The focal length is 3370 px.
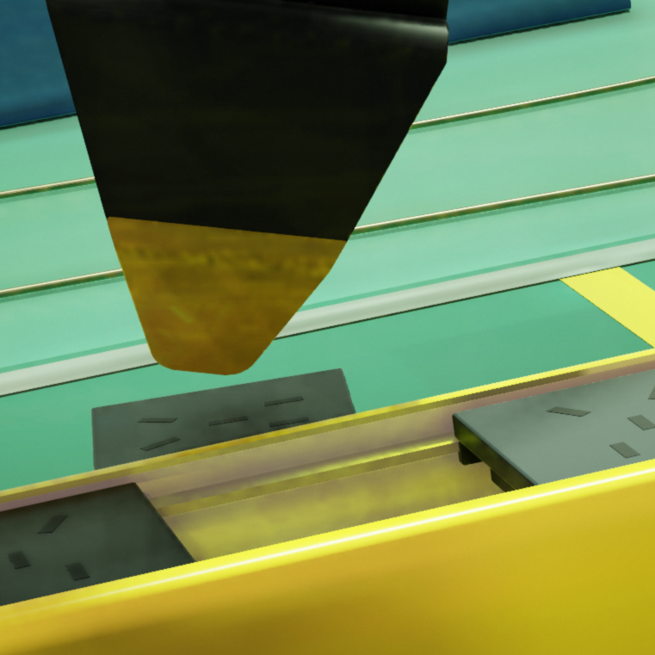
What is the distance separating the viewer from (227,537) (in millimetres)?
496

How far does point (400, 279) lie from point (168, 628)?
32.6cm

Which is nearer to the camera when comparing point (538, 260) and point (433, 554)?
point (433, 554)

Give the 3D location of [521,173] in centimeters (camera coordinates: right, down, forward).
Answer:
(4.8, -3.8, 84.0)

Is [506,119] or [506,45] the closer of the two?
[506,119]

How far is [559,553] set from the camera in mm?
451

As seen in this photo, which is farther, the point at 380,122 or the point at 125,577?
the point at 380,122

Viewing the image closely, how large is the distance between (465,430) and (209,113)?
0.060m

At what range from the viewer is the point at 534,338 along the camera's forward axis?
2.290 ft

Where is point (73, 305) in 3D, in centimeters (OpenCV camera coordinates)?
(-5.9, -0.5, 77.8)

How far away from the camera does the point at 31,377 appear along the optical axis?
0.723 metres

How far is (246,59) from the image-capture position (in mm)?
493

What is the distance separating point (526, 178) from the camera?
0.834 metres

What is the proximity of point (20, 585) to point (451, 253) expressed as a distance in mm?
336

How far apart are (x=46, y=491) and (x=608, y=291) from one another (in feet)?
0.859

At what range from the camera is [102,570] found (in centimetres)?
45.1

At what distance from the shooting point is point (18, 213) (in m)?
0.877

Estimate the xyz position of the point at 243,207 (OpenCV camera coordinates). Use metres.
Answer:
(-0.013, -0.018, 0.500)

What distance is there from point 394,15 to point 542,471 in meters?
0.077

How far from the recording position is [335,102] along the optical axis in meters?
0.496

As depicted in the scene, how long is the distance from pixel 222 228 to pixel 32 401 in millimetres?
214

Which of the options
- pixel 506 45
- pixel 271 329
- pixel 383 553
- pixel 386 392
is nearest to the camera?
pixel 383 553

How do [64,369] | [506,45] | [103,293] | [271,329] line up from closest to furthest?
[271,329]
[64,369]
[103,293]
[506,45]
